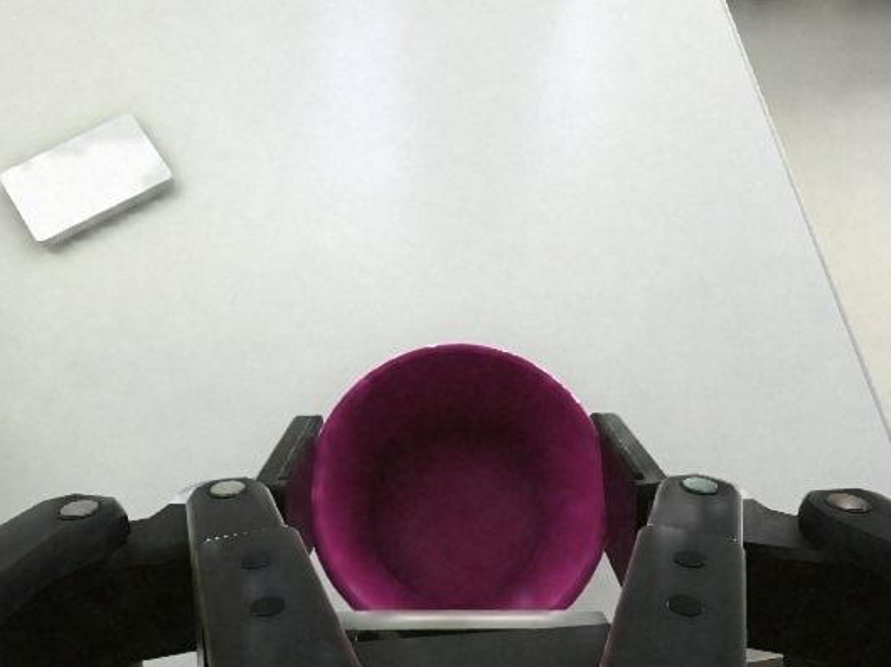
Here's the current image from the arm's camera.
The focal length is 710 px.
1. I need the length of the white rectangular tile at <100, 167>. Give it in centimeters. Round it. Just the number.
5
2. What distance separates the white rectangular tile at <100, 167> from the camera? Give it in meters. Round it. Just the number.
0.25
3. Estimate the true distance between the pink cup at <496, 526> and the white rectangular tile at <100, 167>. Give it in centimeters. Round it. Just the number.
18
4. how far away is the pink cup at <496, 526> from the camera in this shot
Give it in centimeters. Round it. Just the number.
16
